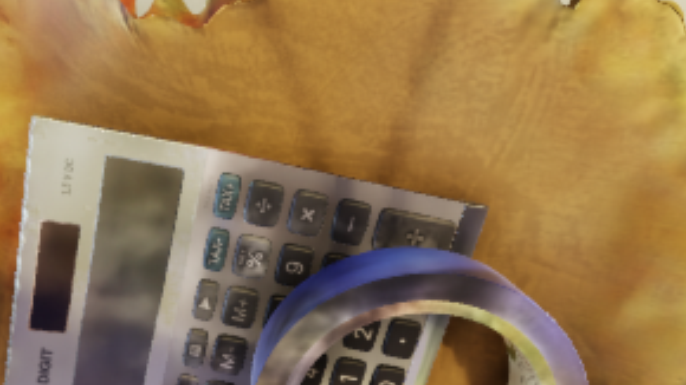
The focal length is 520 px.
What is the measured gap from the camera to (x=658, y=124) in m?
0.154

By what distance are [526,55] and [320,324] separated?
0.092 m

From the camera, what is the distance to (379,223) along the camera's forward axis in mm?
165

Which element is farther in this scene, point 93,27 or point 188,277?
point 188,277

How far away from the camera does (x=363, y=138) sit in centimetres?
17.3

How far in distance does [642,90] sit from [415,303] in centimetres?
8.1

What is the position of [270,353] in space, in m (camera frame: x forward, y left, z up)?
(0.144, 0.022, -0.046)

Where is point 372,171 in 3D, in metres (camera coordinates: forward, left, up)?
(0.178, -0.008, 0.007)

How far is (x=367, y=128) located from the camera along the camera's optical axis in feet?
0.561

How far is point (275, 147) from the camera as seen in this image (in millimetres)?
172

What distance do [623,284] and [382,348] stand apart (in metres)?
0.075

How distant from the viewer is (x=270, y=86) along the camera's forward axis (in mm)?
158

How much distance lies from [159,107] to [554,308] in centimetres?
14.2

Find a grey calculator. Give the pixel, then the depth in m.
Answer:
[195,225], 0.157 m

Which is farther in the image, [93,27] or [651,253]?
[651,253]

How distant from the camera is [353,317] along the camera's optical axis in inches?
5.70

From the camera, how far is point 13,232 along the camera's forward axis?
16.1 centimetres
